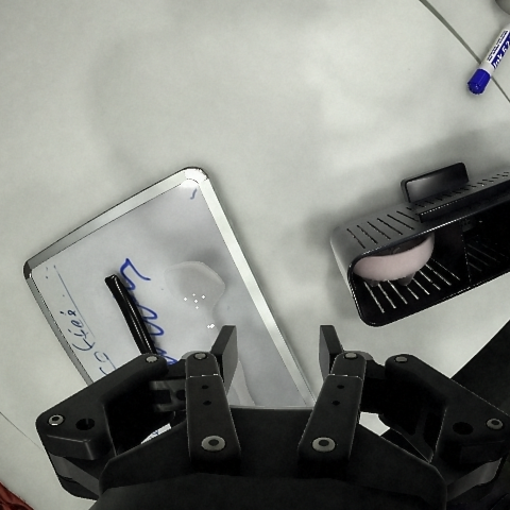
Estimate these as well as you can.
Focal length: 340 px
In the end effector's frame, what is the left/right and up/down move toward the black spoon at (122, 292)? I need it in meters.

left: 0.175m, down: 0.021m

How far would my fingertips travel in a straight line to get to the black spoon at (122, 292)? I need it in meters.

0.242m

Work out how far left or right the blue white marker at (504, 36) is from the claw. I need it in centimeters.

right: 25.7cm

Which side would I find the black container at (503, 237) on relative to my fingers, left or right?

right

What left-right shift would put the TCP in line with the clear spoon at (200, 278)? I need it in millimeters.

left: 82mm

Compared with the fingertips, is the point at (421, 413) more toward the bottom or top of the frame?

bottom

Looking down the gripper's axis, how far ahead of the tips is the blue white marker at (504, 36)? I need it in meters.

0.147m

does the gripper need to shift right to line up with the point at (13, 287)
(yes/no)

no

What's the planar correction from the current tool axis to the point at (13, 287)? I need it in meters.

left: 0.377m, down: 0.028m

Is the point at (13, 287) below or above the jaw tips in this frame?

above

